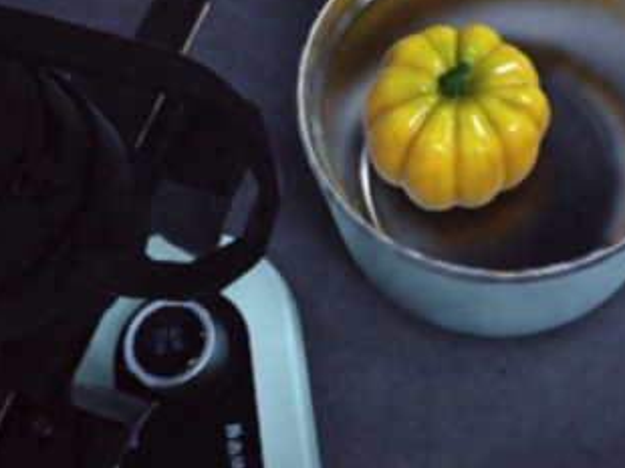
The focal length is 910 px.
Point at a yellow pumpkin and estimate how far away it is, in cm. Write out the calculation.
Pixel: (480, 99)
Edge pixels: (421, 31), (487, 203)
Size in pixels = √((487 - 421)² + (203 - 31)²) = 184 px
Physical size ≈ 8.1 cm
Depth = focal length · physical size / size in pixels = 910 · 8.1 / 184 = 40.1 cm
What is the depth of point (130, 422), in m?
0.254
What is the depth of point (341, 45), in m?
0.380
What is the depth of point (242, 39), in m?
0.468
